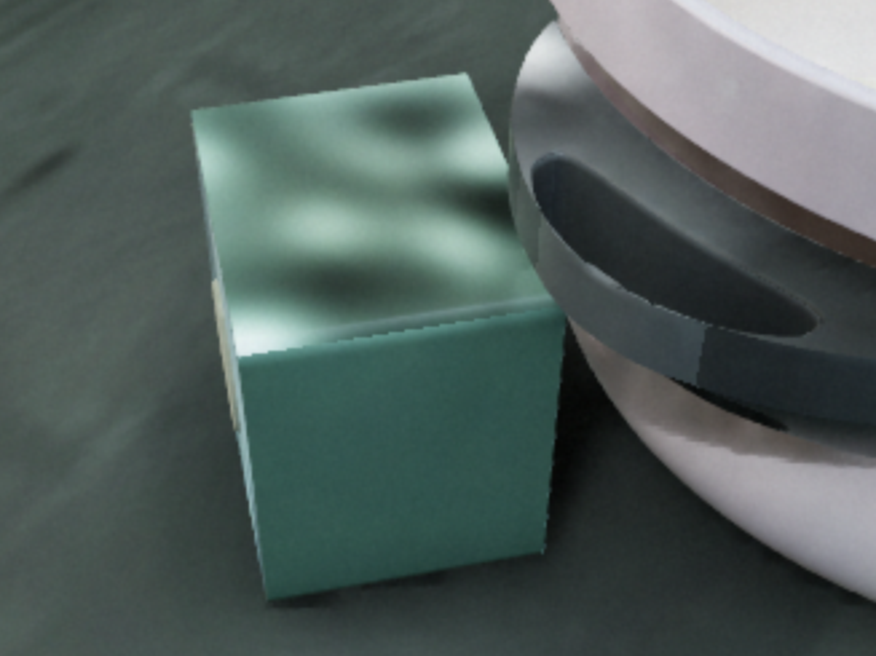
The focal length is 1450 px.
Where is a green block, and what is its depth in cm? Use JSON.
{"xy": [419, 400], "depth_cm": 13.2}
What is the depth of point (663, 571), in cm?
15.2
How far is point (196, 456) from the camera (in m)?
0.165
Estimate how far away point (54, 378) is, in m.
0.174
